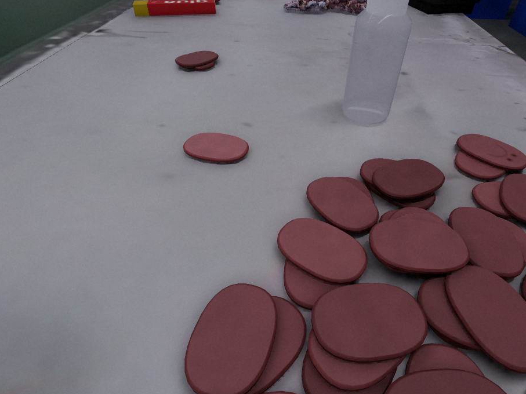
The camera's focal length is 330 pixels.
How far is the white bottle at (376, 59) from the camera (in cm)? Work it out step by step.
True size ≈ 5.8 cm
Edge pixels: (367, 123), (384, 14)
Size in the image = sqrt((384 - 367)^2 + (123 - 14)^2) = 110 px
Depth = focal length * true size / size in the image = 330 * 5.8 / 110 = 17.4 cm
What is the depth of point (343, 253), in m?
0.121
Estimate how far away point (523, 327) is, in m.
0.098
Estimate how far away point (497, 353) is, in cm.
9.2
